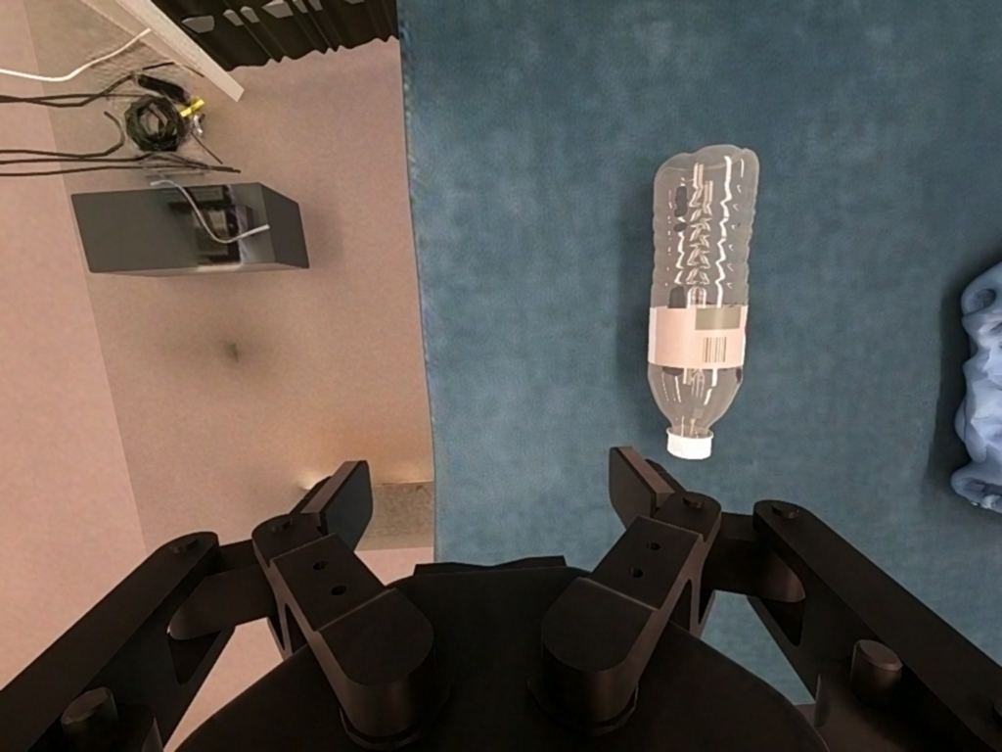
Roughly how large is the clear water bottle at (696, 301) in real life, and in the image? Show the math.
True span ≈ 19.6 cm
Edge pixels: (685, 436), (709, 145)
Span in pixels = √((709 - 685)² + (436 - 145)²) = 292 px
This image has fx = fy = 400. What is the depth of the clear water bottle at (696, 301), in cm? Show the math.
Depth = focal length · true span / span in pixels = 400 · 19.6 / 292 = 26.8 cm
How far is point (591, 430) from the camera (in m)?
0.34
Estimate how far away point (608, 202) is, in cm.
31.1
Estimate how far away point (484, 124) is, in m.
0.30
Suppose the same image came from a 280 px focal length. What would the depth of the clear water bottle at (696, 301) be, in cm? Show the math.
Depth = focal length · true span / span in pixels = 280 · 19.6 / 292 = 18.8 cm
